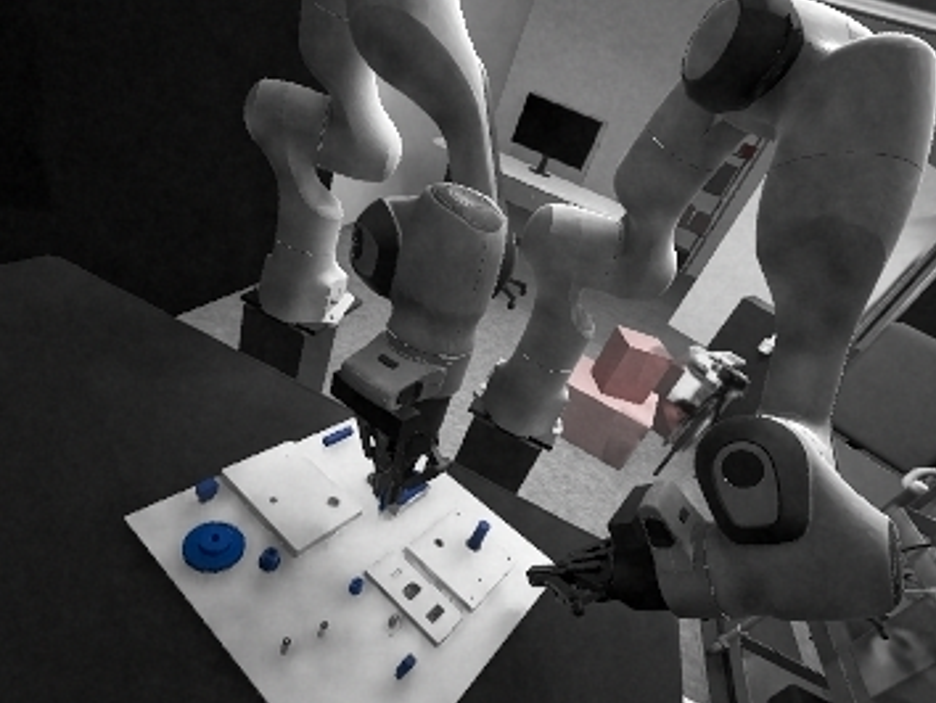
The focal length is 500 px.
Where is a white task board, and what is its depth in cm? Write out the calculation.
Position in the image: (337, 532)
Endpoints: (267, 450), (459, 698)
Size in pixels = sqrt((459 - 267)**2 + (698 - 450)**2) = 314 px
Physical size ~ 37.9 cm
Distance = focal length * physical size / size in pixels = 500 * 37.9 / 314 = 60.4 cm
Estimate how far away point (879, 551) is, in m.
0.37
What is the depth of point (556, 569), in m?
0.58
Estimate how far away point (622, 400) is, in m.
2.33
